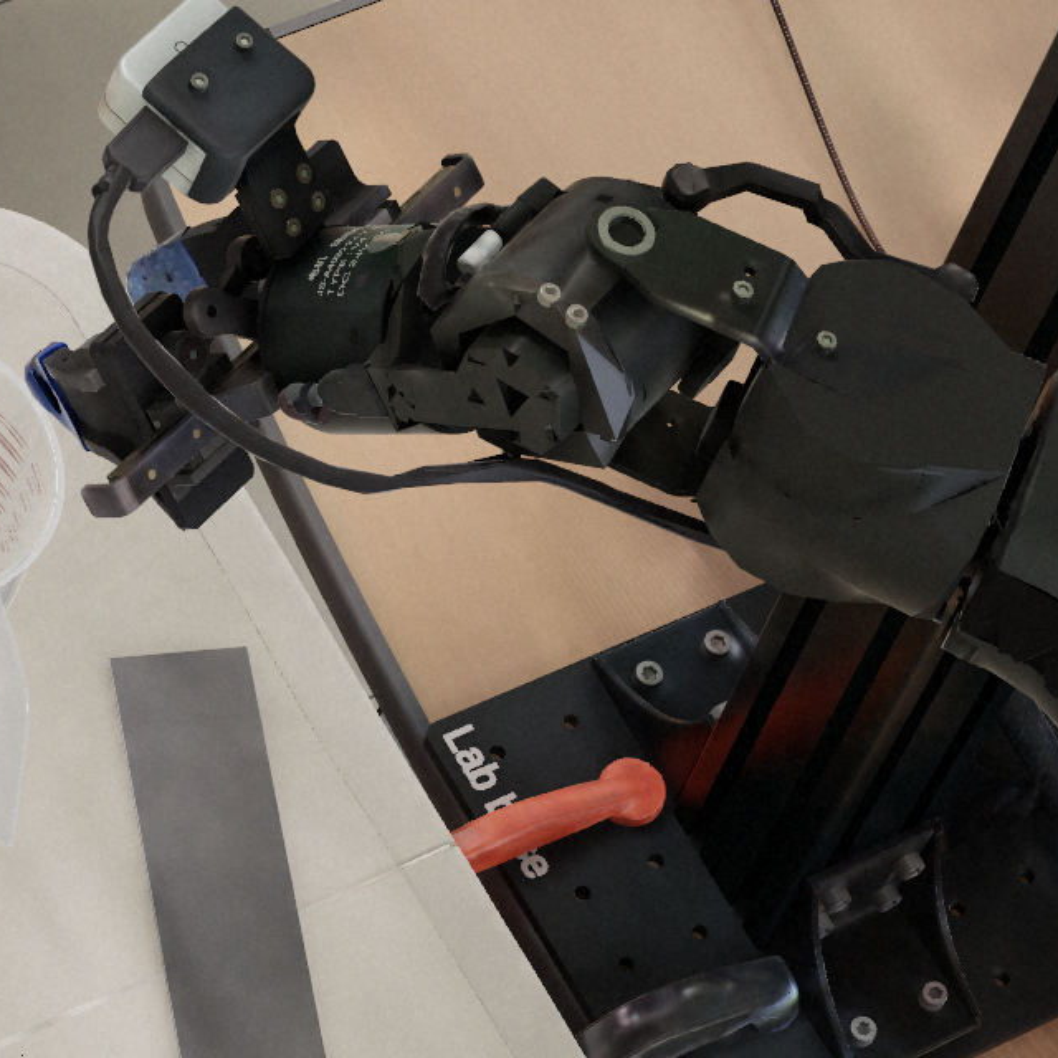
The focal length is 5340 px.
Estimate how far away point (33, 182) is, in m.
2.87
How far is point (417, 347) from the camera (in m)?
1.41
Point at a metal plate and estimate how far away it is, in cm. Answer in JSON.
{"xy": [197, 883], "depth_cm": 161.1}
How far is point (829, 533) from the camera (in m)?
1.37
